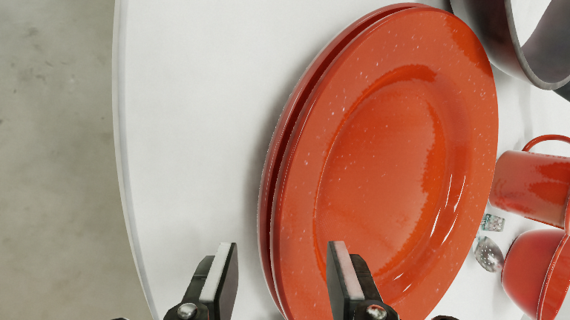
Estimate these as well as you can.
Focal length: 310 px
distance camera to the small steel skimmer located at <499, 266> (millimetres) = 382
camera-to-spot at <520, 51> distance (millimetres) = 223
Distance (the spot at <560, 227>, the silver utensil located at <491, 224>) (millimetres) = 70
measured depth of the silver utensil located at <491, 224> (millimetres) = 400
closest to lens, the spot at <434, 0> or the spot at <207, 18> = spot at <207, 18>
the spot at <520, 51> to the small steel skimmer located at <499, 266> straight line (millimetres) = 283
